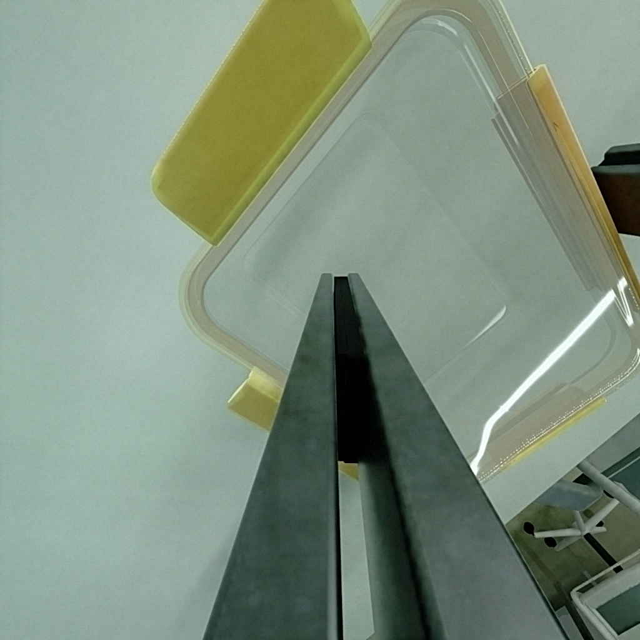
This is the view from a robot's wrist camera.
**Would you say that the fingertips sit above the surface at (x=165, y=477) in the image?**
Yes

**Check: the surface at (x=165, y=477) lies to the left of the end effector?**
Yes

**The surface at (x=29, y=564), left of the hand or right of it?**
left

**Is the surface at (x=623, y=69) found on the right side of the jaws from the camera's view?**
Yes

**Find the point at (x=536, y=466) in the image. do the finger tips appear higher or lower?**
Higher

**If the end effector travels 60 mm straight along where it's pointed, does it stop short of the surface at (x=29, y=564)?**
No

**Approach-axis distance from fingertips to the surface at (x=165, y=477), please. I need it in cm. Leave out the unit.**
5.0

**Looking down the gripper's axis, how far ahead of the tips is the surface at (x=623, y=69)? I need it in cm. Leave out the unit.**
10.5

